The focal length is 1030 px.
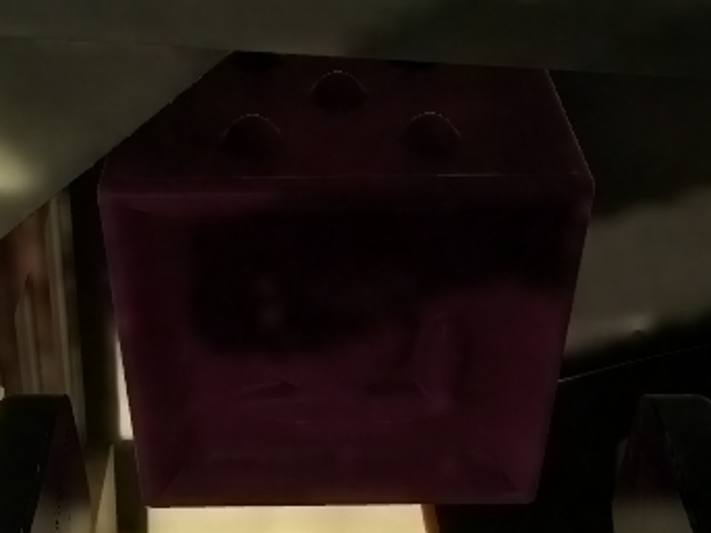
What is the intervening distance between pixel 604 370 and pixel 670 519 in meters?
0.10

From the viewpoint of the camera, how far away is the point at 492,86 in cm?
13.4

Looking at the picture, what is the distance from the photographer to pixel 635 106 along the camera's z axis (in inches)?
6.58

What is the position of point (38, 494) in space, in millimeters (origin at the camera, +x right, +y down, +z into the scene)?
(-29, 21, 94)

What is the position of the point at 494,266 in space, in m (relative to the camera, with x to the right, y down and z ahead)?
(0.016, 0.000, 0.122)

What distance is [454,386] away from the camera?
13.3 cm

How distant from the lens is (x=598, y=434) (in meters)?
0.18

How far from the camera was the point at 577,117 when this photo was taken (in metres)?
0.17

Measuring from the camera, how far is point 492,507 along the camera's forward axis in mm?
181

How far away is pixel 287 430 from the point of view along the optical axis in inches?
5.46

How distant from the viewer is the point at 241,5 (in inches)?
4.01

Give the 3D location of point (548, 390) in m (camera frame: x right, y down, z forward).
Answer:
(0.024, 0.015, 0.130)

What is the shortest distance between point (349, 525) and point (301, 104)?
12.8 cm

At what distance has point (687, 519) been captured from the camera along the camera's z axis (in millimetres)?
95
